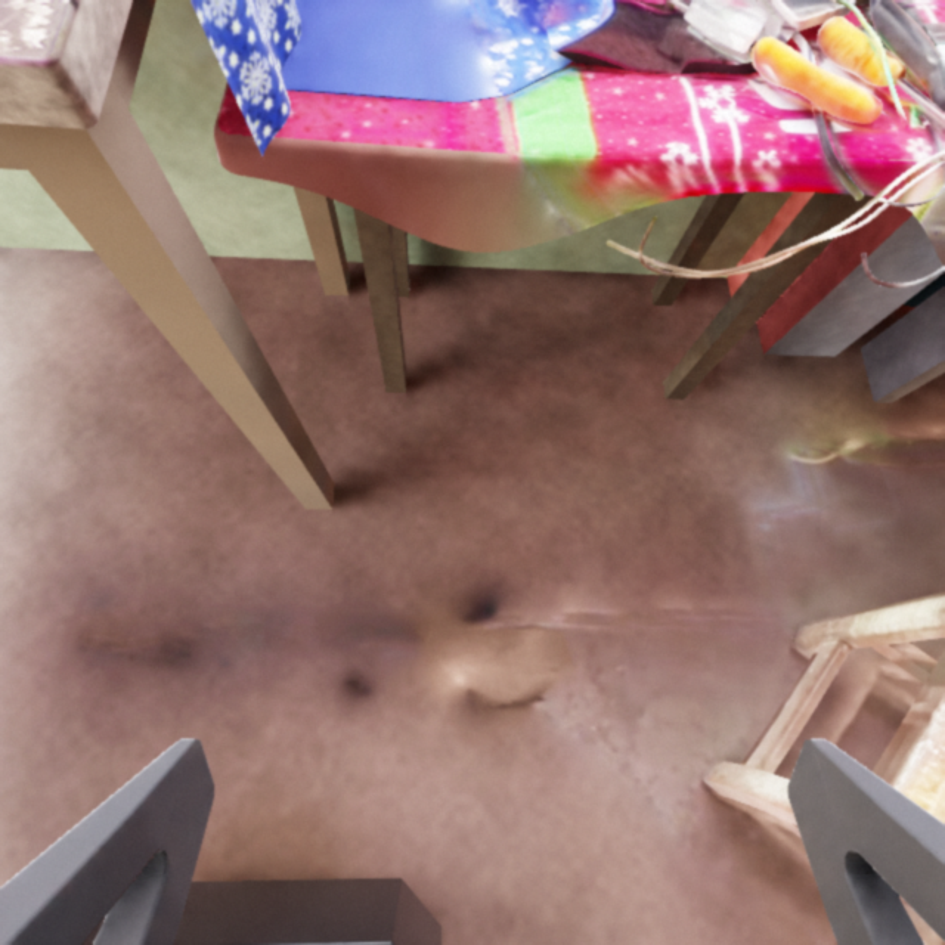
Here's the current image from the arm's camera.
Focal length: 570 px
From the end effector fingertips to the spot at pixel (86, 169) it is 410 mm.
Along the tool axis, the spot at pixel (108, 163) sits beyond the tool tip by 320 mm.
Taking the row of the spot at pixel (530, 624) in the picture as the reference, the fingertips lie below it.
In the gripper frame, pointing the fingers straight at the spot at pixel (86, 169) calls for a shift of 235 mm left and 96 mm up.
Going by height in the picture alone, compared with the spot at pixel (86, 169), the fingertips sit lower.
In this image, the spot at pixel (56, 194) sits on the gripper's left.
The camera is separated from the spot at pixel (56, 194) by 359 mm.
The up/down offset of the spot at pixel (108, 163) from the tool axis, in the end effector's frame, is 99 mm up.
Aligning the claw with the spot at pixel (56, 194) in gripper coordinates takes 266 mm left and 82 mm up.
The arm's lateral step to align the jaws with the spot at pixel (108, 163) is 220 mm left.
